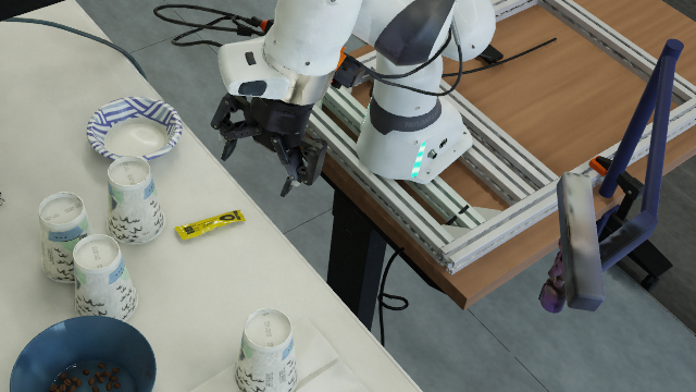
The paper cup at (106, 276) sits 3.8 ft from the camera.
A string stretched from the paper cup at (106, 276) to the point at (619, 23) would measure 4.5 ft.
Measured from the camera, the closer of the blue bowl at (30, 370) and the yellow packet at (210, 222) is the blue bowl.
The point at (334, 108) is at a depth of 5.7 ft.
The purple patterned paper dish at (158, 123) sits 4.8 ft from the camera.
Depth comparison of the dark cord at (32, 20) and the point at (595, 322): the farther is the point at (595, 322).
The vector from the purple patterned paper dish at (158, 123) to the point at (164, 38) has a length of 5.2 ft.
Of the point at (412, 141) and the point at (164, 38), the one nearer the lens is the point at (412, 141).
